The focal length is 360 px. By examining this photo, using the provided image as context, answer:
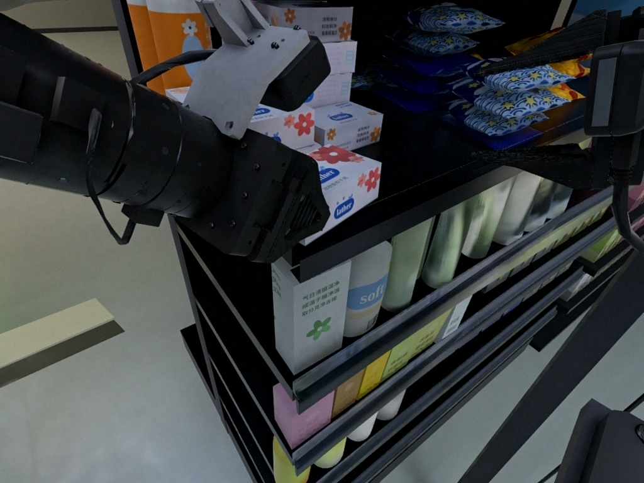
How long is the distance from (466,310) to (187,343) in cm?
105.5

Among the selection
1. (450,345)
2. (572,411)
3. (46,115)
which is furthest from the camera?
(572,411)

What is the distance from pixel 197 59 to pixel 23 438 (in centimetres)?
152.7

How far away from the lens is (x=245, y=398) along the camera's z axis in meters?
0.835

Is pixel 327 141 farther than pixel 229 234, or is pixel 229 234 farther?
pixel 327 141

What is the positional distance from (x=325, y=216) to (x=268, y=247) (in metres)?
0.075

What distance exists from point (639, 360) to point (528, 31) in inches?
57.86

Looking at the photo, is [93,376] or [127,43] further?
[93,376]

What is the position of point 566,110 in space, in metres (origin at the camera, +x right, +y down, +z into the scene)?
(0.414, -0.222, 0.604)

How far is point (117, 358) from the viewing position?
1.439 m

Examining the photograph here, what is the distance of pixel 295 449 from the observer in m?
0.552

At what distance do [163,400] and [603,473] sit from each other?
1.443 metres

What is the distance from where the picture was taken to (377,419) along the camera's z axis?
2.661 feet

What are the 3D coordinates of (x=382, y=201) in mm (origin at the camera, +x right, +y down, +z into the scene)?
(57, -38, 341)

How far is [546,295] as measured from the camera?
1.123 m

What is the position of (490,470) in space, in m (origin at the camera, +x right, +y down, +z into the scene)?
(0.371, 0.505, 0.786)

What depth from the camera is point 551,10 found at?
3.433 feet

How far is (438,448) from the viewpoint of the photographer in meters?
1.229

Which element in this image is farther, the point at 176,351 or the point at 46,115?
the point at 176,351

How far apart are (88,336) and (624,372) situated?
2.265m

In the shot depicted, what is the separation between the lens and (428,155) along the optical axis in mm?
430

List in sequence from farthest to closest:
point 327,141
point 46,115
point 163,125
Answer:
point 327,141 > point 163,125 > point 46,115

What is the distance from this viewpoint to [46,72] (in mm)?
120
